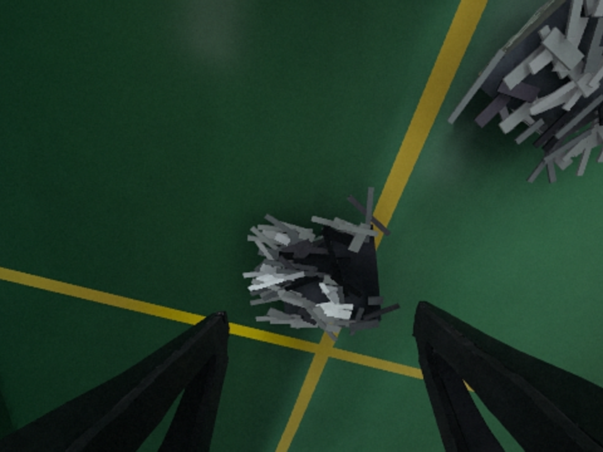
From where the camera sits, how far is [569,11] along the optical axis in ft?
0.197

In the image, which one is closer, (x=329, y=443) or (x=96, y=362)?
(x=96, y=362)

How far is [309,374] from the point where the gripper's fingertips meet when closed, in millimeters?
102

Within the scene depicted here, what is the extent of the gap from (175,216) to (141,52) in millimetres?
67

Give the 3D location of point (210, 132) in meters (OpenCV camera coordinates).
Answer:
(-0.038, -0.040, 0.112)

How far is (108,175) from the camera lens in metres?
0.124

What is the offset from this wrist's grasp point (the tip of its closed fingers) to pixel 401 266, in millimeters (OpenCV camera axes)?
(46, -13, 39)

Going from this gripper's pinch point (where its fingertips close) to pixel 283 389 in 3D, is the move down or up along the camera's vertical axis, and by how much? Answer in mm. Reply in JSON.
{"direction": "down", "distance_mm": 80}

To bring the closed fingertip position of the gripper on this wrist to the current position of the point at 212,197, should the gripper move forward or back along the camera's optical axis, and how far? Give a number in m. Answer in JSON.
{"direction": "forward", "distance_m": 0.029}

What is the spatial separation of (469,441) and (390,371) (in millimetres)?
112

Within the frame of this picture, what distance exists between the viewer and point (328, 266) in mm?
104

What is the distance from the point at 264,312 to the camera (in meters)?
0.153

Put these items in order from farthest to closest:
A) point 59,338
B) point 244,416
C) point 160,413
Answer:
point 244,416 → point 59,338 → point 160,413

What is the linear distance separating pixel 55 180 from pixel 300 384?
0.592 feet

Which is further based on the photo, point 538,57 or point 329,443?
point 329,443

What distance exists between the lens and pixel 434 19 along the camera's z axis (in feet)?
0.294

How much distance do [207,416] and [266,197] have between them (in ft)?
0.274

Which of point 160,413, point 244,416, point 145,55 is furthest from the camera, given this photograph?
point 244,416

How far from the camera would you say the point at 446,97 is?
0.099 m

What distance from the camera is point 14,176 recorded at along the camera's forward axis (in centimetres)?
12.7

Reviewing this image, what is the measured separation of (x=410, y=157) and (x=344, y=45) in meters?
0.051

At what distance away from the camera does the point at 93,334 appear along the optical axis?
6.65 inches

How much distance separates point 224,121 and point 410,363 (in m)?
0.178

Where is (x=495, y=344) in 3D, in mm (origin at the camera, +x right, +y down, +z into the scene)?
(46, 28, 57)

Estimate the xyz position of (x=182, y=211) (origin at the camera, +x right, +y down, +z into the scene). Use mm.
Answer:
(-56, -7, 129)

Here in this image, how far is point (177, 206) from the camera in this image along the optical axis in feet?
0.420

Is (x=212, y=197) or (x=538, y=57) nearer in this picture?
(x=538, y=57)
